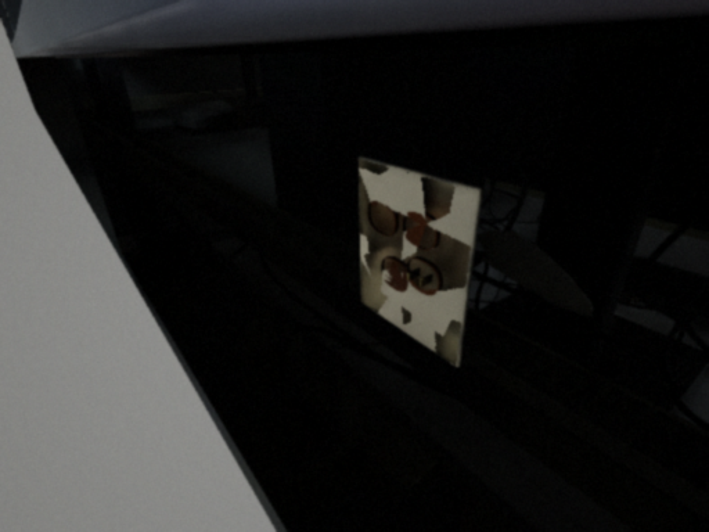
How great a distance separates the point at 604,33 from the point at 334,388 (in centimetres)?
101.2

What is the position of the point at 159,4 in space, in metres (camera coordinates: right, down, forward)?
(-0.045, -0.060, 0.093)

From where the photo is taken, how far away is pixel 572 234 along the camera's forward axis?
0.364 m

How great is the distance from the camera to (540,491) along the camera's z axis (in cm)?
35.6

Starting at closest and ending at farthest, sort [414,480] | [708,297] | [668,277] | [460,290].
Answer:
[460,290], [708,297], [668,277], [414,480]

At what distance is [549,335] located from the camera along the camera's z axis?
417mm

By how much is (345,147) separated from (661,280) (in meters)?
0.546

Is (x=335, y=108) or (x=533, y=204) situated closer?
(x=335, y=108)

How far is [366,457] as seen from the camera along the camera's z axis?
1.171 meters

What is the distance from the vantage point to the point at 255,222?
1.867 ft

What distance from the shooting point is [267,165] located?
139.2cm

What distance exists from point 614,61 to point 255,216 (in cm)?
44.2

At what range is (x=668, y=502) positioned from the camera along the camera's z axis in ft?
0.713

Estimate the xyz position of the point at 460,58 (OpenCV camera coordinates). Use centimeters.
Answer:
(13.6, -26.5, 51.4)

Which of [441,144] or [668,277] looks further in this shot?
[668,277]

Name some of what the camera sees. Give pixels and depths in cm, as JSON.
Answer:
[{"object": "white rectangular panel", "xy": [441, 218], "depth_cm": 26.5}]

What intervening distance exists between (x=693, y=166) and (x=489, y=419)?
0.291m

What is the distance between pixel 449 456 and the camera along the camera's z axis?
1.297ft
